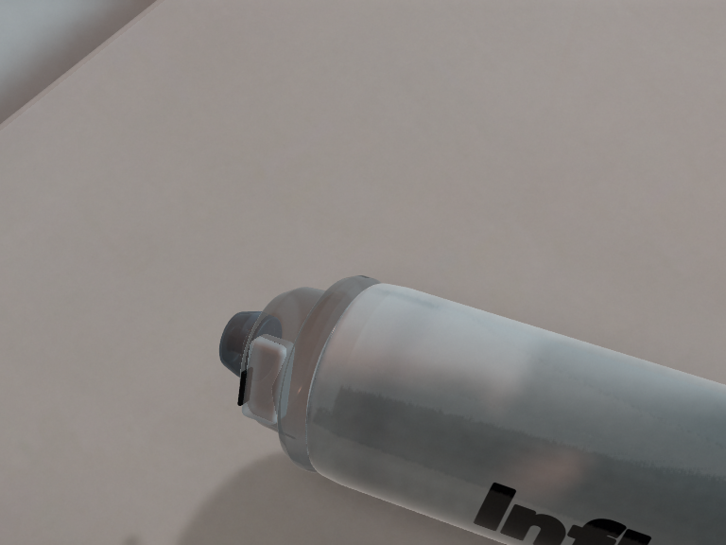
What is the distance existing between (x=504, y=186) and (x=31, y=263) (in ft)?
0.34

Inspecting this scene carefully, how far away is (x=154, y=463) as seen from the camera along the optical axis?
11.94 inches

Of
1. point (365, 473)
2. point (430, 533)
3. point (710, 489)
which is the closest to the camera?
point (710, 489)

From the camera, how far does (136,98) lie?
35.6 cm

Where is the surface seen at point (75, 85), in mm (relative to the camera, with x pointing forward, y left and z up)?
(360, 67, 43)

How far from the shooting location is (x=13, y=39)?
1.227 feet

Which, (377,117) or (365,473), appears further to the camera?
(377,117)

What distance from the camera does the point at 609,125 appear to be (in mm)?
341

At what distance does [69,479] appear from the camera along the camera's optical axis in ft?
0.99

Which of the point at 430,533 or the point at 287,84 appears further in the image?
the point at 287,84

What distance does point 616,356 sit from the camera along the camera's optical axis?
0.24 metres

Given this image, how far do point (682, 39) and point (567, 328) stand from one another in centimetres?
8.3

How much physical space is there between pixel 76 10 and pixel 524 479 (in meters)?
0.20

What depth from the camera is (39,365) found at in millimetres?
318

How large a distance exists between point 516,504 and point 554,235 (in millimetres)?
104

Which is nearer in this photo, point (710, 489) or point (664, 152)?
point (710, 489)

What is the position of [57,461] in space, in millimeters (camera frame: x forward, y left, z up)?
(305, 60, -37)

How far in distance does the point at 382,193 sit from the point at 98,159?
0.07m

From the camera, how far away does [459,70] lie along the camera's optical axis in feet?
1.16

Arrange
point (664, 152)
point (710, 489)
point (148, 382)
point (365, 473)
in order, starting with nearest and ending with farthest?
point (710, 489) < point (365, 473) < point (148, 382) < point (664, 152)

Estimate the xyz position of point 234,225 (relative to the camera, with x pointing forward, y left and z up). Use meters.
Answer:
(0.334, 0.028, 0.010)

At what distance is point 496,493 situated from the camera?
23.4 cm

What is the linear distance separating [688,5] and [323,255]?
0.11m
